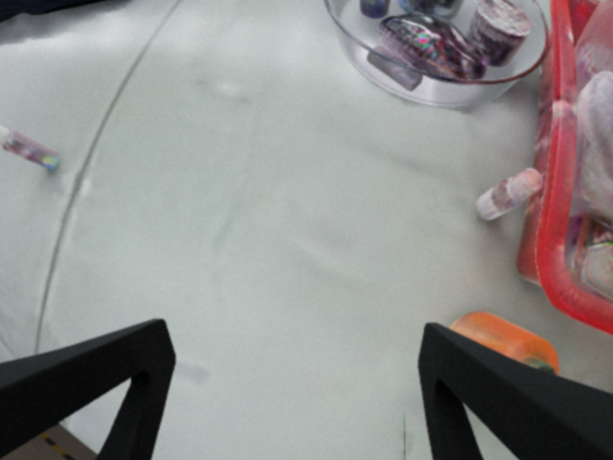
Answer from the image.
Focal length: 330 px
> Could you tell me how far apart the small rounded box located at column 609, row 280 and the spot at column 486, row 27 really are?
(A) 0.329 metres
(B) 0.215 metres
B
> The spot at column 443, row 343 from the spot at column 517, row 182, distance?
(A) 0.071 metres
(B) 0.033 metres
(C) 0.333 metres
(D) 0.154 metres
D
> Measured from the camera, is the spot at column 443, row 343 farther than the small rounded box located at column 609, row 280?
(A) No
(B) Yes
A
> In this picture, how far from the camera is the spot at column 8, row 418?
(A) 0.028 metres
(B) 0.010 metres
(C) 0.017 metres
(D) 0.006 metres
A
> please estimate depth for the spot at column 541, row 77
(A) 0.236 metres
(B) 0.507 metres
(C) 0.346 metres
(D) 0.743 metres
A
> Roughly how far is the spot at column 606, row 97 from the spot at column 8, row 418 in the actual scene?
(A) 0.540 metres
(B) 0.260 metres
(C) 0.777 metres
(D) 0.375 metres
B
